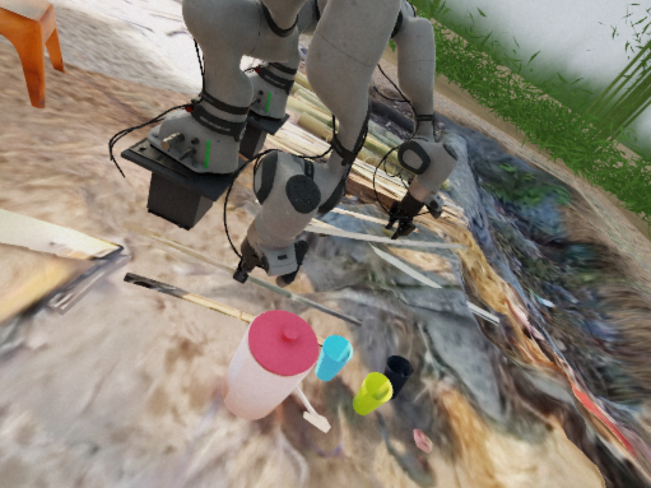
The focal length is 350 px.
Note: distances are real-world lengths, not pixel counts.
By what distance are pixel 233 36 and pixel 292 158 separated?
0.279 m

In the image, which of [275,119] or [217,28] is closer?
[217,28]

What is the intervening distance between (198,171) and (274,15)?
0.395 meters

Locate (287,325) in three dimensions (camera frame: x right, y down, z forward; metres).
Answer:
(-0.067, 0.147, 0.633)

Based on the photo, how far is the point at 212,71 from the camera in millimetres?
794

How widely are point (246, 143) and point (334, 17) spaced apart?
93.9cm

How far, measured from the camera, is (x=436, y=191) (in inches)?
43.93

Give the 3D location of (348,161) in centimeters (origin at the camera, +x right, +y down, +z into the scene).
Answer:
(4.7, -16.1, 68.8)

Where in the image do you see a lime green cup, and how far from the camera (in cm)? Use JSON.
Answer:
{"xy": [373, 393], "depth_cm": 83.4}

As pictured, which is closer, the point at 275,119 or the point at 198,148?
the point at 198,148

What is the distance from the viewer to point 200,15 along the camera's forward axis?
68.7 centimetres

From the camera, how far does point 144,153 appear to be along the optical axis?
0.904 m

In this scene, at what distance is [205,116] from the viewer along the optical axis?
85.6 cm

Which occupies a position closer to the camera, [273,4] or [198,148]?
[273,4]

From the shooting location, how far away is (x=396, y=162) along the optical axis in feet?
6.576

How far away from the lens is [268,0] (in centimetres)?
66.9

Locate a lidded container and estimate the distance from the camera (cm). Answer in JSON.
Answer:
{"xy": [260, 390], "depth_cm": 62.4}

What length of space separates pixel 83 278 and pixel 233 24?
58.8cm

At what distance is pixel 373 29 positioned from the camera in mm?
512
